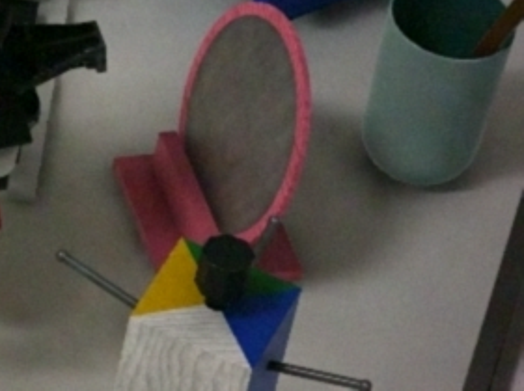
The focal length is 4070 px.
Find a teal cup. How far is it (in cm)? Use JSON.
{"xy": [403, 133], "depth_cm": 227.6}
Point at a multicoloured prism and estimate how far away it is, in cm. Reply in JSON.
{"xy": [202, 293], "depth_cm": 193.4}
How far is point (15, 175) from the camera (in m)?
2.265
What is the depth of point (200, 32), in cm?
238.7
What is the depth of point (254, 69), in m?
2.212
